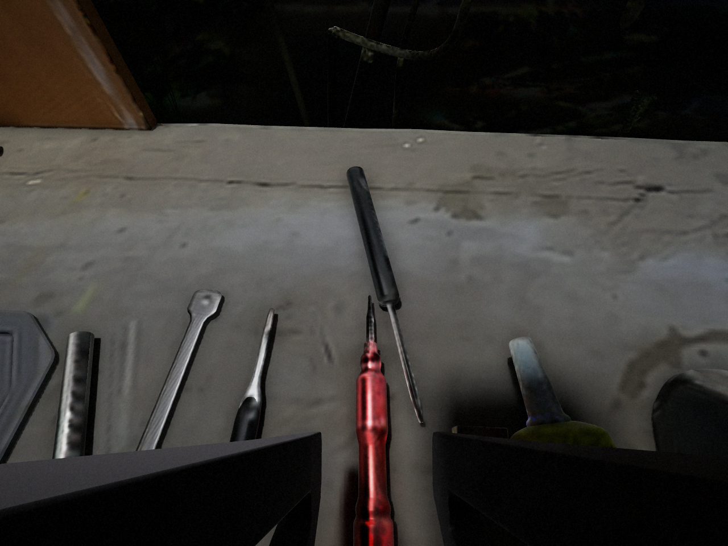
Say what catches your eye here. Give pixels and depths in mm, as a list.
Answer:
- black screwdriver [385, 284]: 128 mm
- red screwdriver [369, 442]: 99 mm

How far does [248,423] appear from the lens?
0.11m

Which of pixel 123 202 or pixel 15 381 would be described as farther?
pixel 123 202

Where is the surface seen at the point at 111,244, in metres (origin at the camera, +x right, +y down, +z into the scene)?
(-0.115, -0.013, 0.149)

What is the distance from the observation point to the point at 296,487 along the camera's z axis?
52mm

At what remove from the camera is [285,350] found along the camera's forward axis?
0.407 feet

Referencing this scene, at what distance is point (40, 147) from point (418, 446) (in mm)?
247

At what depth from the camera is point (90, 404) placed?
11.5cm

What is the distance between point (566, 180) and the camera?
167 mm

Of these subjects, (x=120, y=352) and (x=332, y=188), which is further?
(x=332, y=188)

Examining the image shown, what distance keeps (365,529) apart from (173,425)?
71mm

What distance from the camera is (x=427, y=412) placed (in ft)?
0.37

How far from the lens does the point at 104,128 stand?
0.620ft

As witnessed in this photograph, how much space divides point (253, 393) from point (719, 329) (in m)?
0.18

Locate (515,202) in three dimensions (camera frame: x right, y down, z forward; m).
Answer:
(0.073, -0.034, 0.160)

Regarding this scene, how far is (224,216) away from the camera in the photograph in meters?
0.16

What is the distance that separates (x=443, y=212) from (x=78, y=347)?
0.511 ft

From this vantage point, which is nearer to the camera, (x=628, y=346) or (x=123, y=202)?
(x=628, y=346)
